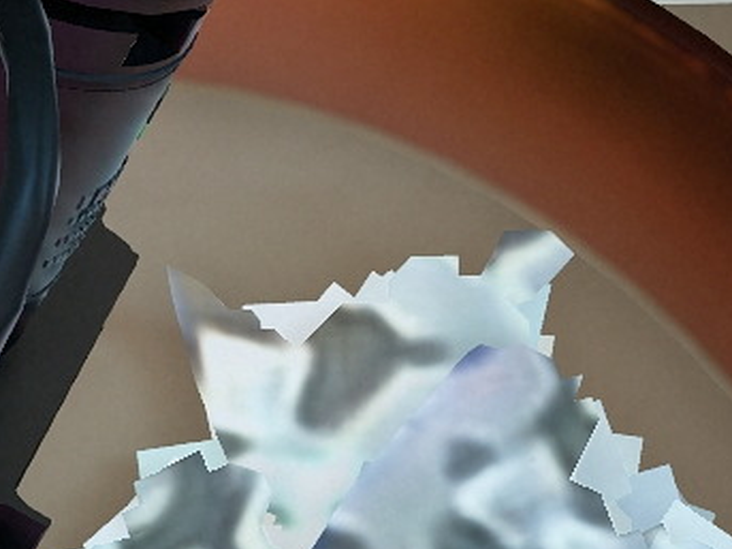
**Question:** Camera-to-surface at column 408, row 432 range?
**Answer:** 54.4 centimeters

**Question:** distance from the surface at column 325, row 400 to the surface at column 107, row 430?
**Answer:** 3.8 centimeters

**Question:** distance camera the surface at column 449, row 193
**Answer:** 59.6 centimeters

**Question:** How far does the surface at column 237, row 511 lie from the point of view of this shot?
**Answer:** 54.9 centimeters

**Question:** Could you estimate how far the surface at column 455, row 54 is from the camera?
**Answer:** 56.3 centimeters

**Question:** Is the surface at column 325, row 400 located more distant from the camera compared to the surface at column 97, row 276? (yes/no)
**Answer:** yes

